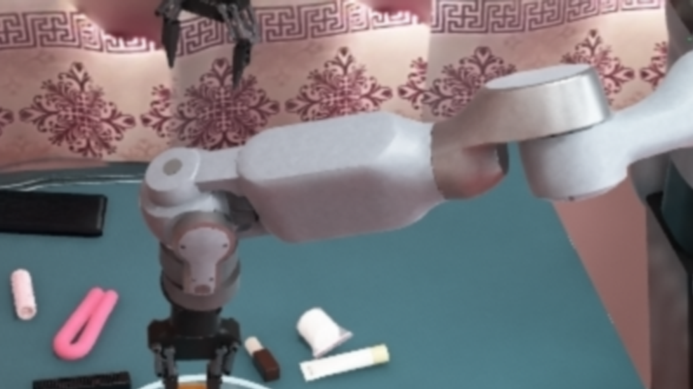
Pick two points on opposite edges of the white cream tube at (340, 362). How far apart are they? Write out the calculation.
True size ~ 8.0 cm
Edge pixels: (302, 372), (371, 355)
Apparent size = sqrt((371 - 302)**2 + (372 - 355)**2) = 71 px
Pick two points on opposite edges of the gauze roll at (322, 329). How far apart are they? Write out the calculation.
True size ~ 5.1 cm
Edge pixels: (310, 310), (334, 347)
Apparent size = sqrt((334 - 310)**2 + (347 - 310)**2) = 44 px
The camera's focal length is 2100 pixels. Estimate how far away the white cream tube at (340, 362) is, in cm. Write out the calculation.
Depth = focal length * true size / apparent size = 2100 * 8.0 / 71 = 236.6 cm
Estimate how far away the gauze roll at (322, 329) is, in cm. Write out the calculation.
Depth = focal length * true size / apparent size = 2100 * 5.1 / 44 = 243.4 cm
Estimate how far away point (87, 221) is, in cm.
253.4
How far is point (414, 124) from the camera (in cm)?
187.0
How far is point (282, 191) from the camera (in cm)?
187.9
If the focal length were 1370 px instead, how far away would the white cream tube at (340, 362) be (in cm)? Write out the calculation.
Depth = focal length * true size / apparent size = 1370 * 8.0 / 71 = 154.4 cm
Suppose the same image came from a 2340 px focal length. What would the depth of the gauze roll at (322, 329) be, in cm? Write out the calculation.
Depth = focal length * true size / apparent size = 2340 * 5.1 / 44 = 271.2 cm
